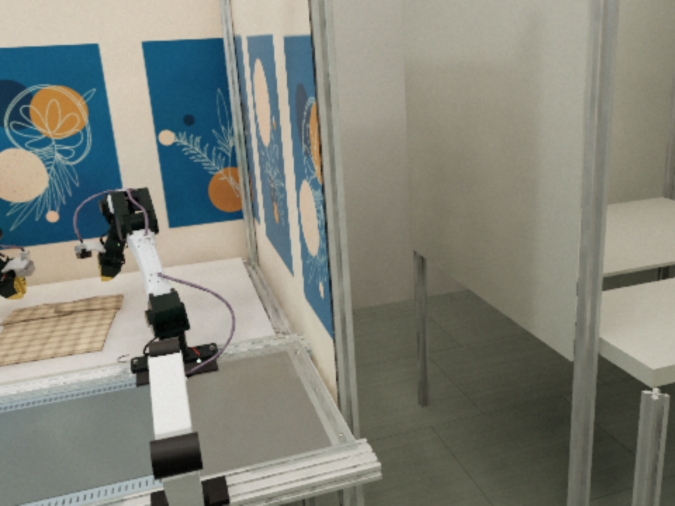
### Depth reading at the buttoned shirt at (87, 328), in metres?
~1.80 m

### In terms of depth, which comes first from the camera: the surface at (204, 491) or the surface at (324, 249)?
The surface at (204, 491)

### hey which is further back, the surface at (13, 18) or the surface at (508, 152)
The surface at (13, 18)

### Give me the depth of the surface at (6, 99). Use metres.
~2.04 m

### What's the camera's distance to the surface at (342, 234), in metres?
~1.32 m

### distance camera the surface at (540, 270)
Use metres.
~1.65 m

### Distance, the buttoned shirt at (87, 328) to the surface at (6, 99), in metres?
~0.79 m

### What distance separates the surface at (13, 18) from the surface at (204, 491), in metres?
~1.66 m

